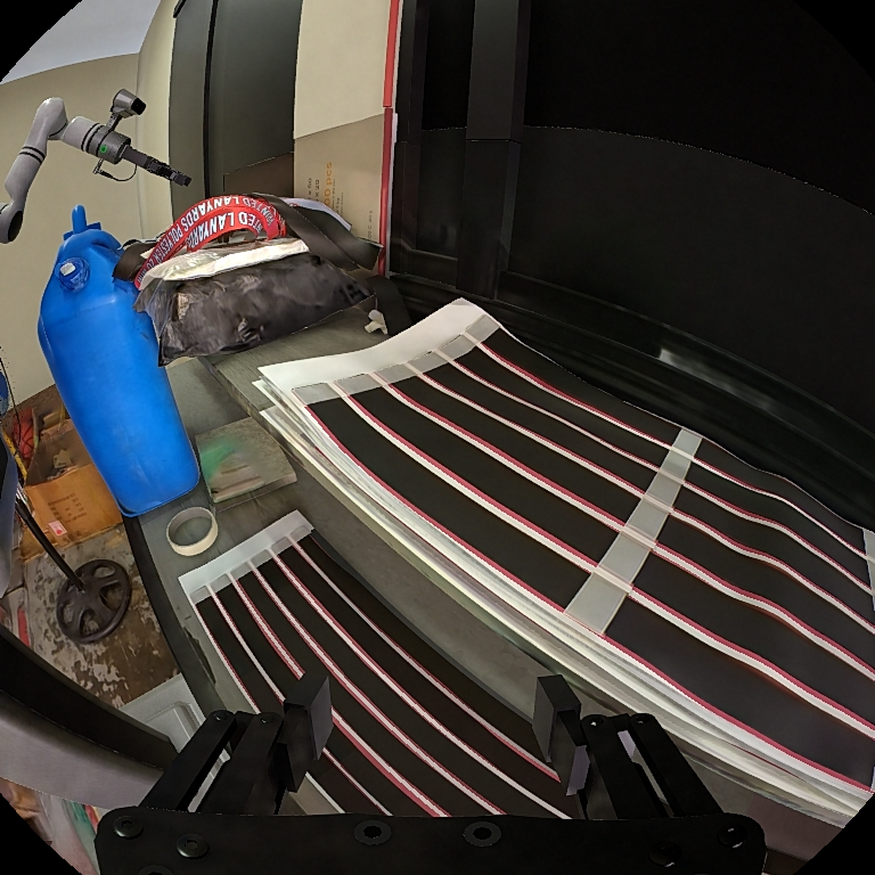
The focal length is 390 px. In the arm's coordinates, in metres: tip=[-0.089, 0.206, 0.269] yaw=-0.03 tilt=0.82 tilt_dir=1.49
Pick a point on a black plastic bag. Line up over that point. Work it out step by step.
Black plastic bag: pixel (289, 287)
Going straight down, the gripper lands at: (417, 779)
Offset right in the image ≈ -0.154 m
Offset up in the image ≈ 0.358 m
Image right, in the arm's axes = (cos(yaw), sin(yaw)) = (cos(-0.03), sin(-0.03)) = (1.000, -0.030)
Image up, in the arm's axes = (-sin(yaw), cos(yaw)) = (0.030, 1.000)
Move = offset right · image right + offset up · image up = -0.154 · (1.000, -0.030) + 0.358 · (0.030, 1.000) = (-0.143, 0.363) m
Goal = tip + move = (-0.089, 0.206) + (-0.143, 0.363) = (-0.232, 0.569) m
Length of the move = √((-0.143)² + 0.363²) = 0.390 m
Lined up to begin with (within 0.02 m)? 0.390 ≥ 0.02, so no
